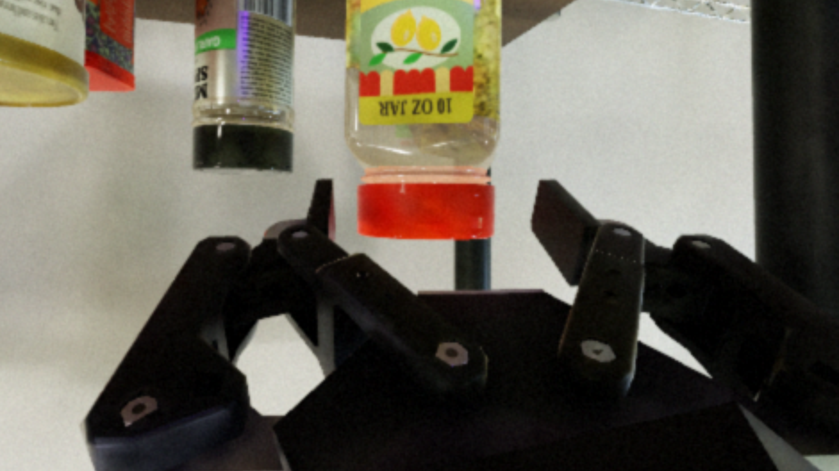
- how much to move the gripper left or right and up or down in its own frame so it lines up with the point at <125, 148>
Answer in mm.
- left: 249 mm, then down: 63 mm
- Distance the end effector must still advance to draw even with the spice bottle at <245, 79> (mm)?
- 75 mm
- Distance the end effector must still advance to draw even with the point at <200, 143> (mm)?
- 64 mm
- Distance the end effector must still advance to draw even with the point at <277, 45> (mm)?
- 92 mm
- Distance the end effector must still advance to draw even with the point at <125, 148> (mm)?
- 247 mm
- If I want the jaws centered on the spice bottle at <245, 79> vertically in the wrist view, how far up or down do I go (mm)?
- up: 31 mm
